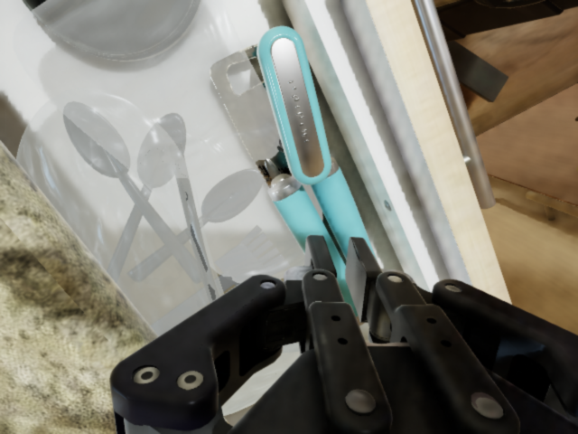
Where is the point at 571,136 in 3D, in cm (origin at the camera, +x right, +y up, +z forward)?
(54.7, 15.7, 72.1)

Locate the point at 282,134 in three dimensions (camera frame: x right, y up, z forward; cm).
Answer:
(-0.4, 4.7, 21.0)

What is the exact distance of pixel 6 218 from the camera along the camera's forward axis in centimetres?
13.0

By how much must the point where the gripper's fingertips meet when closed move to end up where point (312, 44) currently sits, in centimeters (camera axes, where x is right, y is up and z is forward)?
(-0.8, 11.5, 3.6)

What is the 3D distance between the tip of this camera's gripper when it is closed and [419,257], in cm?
8.9

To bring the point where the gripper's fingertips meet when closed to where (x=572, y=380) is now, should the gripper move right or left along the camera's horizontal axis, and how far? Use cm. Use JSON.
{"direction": "right", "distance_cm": 4.6}

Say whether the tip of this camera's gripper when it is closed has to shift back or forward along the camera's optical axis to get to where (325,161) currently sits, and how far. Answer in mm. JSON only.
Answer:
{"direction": "forward", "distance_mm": 43}

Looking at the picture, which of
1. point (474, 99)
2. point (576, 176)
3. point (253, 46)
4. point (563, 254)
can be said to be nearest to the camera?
point (253, 46)

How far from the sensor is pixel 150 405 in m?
0.08

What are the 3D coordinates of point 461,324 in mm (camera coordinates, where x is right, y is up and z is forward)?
(57, -35, 122)

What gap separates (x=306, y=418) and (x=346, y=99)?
0.17 m

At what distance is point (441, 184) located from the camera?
0.19 metres

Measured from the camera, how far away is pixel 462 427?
0.07 meters

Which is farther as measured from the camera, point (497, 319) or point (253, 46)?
point (253, 46)

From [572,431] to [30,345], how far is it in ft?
0.56

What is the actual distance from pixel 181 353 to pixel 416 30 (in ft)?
0.52

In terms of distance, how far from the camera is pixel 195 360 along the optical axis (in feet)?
0.28

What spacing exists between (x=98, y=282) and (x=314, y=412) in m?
0.12

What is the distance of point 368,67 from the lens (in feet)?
0.63

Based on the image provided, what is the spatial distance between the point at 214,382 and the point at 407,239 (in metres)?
0.18

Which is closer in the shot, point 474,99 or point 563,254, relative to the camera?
point 563,254

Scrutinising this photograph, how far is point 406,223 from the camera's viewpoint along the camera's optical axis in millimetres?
228

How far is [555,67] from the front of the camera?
100.6 centimetres

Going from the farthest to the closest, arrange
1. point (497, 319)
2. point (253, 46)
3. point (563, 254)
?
1. point (563, 254)
2. point (253, 46)
3. point (497, 319)

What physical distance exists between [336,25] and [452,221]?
0.12m

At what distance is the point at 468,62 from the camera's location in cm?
89.8

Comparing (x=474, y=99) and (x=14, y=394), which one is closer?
(x=14, y=394)
